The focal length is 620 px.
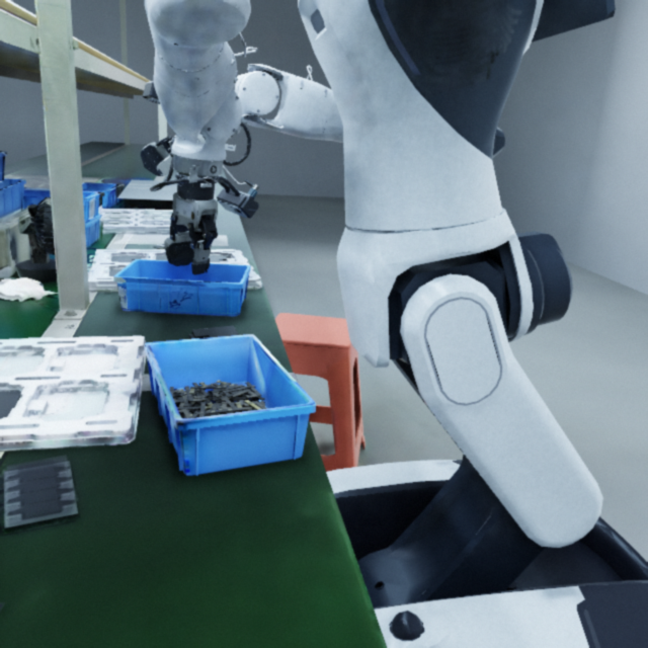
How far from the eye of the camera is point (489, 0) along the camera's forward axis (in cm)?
69.1

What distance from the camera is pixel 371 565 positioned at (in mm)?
1166

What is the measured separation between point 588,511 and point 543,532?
0.257 feet

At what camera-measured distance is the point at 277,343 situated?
917 millimetres

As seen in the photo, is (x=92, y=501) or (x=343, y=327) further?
(x=343, y=327)

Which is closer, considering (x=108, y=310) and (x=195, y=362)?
(x=195, y=362)

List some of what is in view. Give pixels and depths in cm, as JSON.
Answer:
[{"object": "blue bin", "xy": [270, 439], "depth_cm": 58.8}, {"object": "white tray", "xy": [76, 373], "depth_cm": 76.7}, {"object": "white rag", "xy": [13, 294], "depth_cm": 104.9}, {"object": "white metal post", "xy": [63, 74], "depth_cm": 89.1}]

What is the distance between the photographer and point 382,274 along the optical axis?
81.0 centimetres

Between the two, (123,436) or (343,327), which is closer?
(123,436)

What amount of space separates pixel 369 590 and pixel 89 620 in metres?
0.806

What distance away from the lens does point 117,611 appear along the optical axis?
413 mm

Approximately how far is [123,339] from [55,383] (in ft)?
0.503

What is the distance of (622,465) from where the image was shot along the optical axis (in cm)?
208.3

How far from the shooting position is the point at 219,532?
1.632 ft

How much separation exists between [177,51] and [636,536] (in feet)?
5.576

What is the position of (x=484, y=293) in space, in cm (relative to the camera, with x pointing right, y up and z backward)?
(21.1, 4.1, -81.8)

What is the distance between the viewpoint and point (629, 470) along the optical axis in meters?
2.054

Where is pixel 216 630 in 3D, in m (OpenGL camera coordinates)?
(-0.070, -0.198, -0.403)
